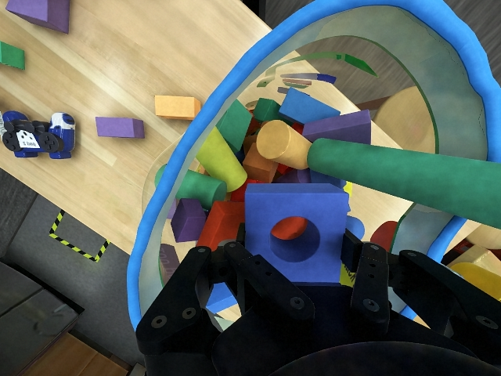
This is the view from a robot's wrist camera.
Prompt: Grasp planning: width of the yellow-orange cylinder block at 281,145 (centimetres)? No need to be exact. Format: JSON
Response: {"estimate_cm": 4}

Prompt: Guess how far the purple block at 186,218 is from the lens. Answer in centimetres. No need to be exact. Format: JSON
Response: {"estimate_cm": 17}

